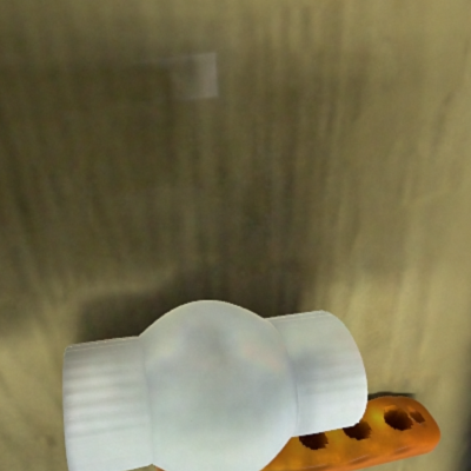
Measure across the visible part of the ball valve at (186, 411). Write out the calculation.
Physical size ≈ 6.9 cm
Endpoints: (64, 445), (362, 363)
Apparent size = √((362 - 64)² + (445 - 363)²) = 309 px
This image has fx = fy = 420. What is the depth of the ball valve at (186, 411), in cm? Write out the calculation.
Depth = focal length · physical size / apparent size = 420 · 6.9 / 309 = 9.4 cm
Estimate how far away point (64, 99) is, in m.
0.096
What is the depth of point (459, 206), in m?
0.127
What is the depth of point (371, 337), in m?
0.141
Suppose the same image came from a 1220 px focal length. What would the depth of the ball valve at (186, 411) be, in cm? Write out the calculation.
Depth = focal length · physical size / apparent size = 1220 · 6.9 / 309 = 27.2 cm
